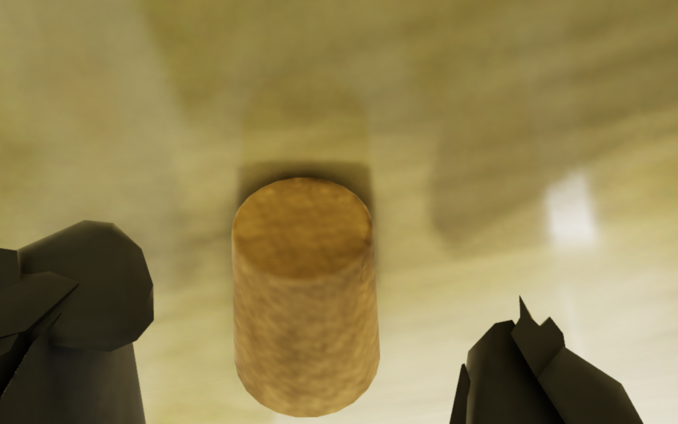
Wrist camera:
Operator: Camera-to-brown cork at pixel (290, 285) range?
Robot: 9.2 centimeters.
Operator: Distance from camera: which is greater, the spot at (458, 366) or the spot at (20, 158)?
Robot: The spot at (458, 366).
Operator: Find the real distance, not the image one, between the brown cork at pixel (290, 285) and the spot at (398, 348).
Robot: 5.8 centimeters.
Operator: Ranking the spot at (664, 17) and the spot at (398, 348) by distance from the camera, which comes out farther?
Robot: The spot at (398, 348).
